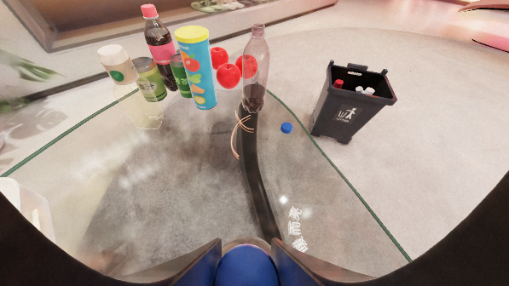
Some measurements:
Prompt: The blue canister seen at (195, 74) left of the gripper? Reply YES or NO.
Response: YES

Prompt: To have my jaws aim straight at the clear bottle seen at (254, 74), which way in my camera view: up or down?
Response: up

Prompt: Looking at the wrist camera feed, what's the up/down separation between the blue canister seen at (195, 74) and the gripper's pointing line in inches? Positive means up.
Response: 3.8

